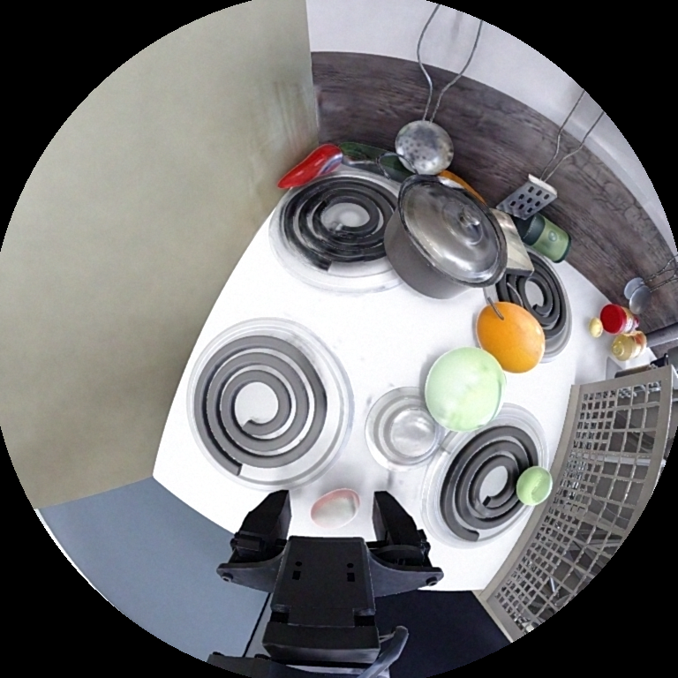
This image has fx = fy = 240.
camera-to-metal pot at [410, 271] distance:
15.2 cm
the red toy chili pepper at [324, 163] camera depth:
17.5 cm
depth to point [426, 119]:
13.8 cm
